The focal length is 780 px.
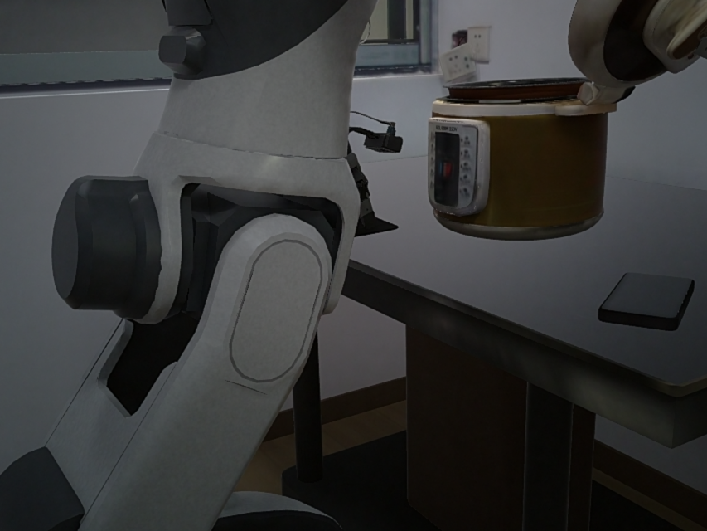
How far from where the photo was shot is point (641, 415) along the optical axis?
2.396 feet

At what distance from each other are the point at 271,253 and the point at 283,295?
5.0 cm

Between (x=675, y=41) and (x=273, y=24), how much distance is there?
0.515 meters

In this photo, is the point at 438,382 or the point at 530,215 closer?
the point at 530,215

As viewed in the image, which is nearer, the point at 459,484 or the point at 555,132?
the point at 555,132

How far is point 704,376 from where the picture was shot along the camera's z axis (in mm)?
710

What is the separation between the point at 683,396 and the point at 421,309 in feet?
1.238

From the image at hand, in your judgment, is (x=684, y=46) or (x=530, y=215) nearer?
(x=684, y=46)

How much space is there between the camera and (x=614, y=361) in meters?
0.749

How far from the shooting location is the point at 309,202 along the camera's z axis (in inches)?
38.45

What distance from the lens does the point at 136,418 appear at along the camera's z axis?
82.6 cm

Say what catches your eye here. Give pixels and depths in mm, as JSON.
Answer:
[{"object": "black phone", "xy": [646, 295], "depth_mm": 894}]

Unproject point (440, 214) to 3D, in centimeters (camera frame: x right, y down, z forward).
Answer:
(14.1, -8.2, 126.7)

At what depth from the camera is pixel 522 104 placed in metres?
1.142

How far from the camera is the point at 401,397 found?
2385 mm

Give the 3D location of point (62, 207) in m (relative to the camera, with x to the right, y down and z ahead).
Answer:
(-0.309, -0.062, 0.828)

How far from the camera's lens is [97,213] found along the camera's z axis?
79.0cm

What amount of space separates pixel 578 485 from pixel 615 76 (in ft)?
2.740
